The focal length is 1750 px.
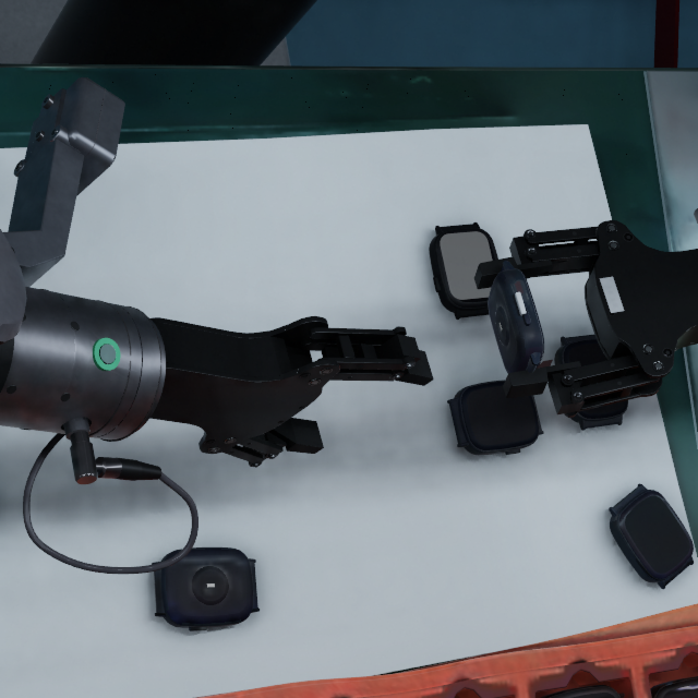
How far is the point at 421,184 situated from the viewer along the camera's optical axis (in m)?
1.060

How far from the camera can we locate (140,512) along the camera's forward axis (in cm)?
93.6

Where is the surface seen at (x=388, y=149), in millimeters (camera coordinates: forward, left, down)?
(1057, -24, -120)

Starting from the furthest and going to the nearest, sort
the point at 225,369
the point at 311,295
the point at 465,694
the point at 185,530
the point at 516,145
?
the point at 516,145, the point at 311,295, the point at 185,530, the point at 465,694, the point at 225,369

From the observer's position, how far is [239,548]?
95.3cm

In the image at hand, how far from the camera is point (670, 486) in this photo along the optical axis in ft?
3.529

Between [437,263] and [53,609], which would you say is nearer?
[53,609]

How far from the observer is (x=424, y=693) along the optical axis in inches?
32.94

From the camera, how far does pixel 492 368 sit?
104.7cm

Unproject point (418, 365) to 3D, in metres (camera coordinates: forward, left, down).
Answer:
(0.821, -0.032, 0.008)

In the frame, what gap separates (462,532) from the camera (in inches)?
39.77

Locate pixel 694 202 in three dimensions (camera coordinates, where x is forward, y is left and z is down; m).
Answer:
(1.137, -0.224, -0.095)

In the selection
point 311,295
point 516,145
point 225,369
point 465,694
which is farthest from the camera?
point 516,145

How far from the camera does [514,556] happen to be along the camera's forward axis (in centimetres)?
102.0

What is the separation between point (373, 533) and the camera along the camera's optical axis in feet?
3.240

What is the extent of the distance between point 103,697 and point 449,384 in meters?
0.277

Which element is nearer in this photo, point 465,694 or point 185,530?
point 465,694

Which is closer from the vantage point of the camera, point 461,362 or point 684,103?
point 461,362

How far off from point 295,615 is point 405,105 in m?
0.323

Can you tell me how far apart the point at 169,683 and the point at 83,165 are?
0.293 metres

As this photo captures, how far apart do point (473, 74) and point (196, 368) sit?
0.420 metres

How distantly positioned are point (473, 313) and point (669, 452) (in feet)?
0.511

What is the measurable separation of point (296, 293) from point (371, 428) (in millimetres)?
88
